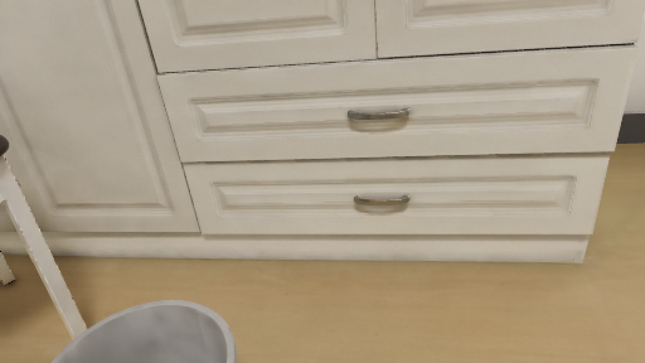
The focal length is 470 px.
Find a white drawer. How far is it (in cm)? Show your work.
Location: (570, 199)
Edges: (192, 201), (601, 192)
Apparent size = √((601 − 192)² + (201 − 192)²) = 409 px
Physical size ≈ 79.1 cm
Depth = focal length × physical size / apparent size = 470 × 79.1 / 409 = 90.9 cm
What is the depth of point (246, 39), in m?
0.810
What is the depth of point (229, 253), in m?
1.082
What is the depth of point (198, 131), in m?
0.908
